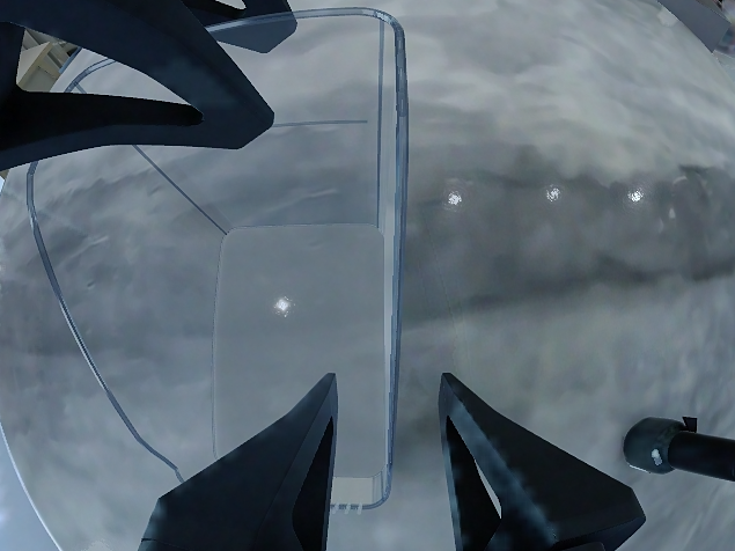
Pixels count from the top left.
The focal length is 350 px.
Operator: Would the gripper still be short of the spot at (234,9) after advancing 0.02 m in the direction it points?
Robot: no
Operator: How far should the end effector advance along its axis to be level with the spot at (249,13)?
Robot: 0.007 m in the pointing direction.
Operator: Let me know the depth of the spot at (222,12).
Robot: 0.065 m or so.
